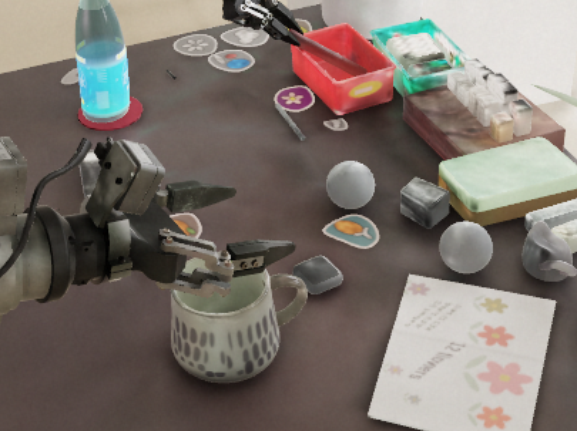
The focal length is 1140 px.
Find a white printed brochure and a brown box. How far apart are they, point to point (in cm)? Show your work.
White printed brochure: pixel (456, 330), depth ≈ 114.9 cm
Brown box: pixel (438, 111), depth ≈ 143.2 cm
Gap across the image ≈ 22.7 cm
Depth gap = 143.2 − 114.9 = 28.3 cm
Straight-line distance = √(gap across the image² + depth gap²) = √(22.7² + 28.3²) = 36.3 cm
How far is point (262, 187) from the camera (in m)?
1.40
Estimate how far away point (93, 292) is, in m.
1.26
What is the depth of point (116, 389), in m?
1.13
